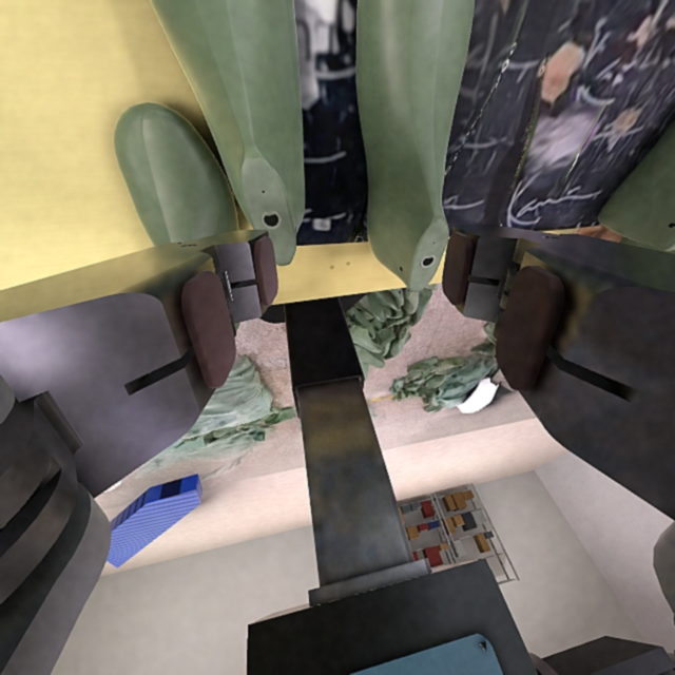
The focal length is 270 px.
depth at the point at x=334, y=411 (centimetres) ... 47.5
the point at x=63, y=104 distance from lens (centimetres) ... 20.3
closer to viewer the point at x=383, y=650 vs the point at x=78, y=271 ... point at x=78, y=271
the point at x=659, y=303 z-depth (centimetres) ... 4.1
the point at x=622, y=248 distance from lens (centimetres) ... 6.8
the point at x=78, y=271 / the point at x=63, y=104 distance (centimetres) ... 25.9
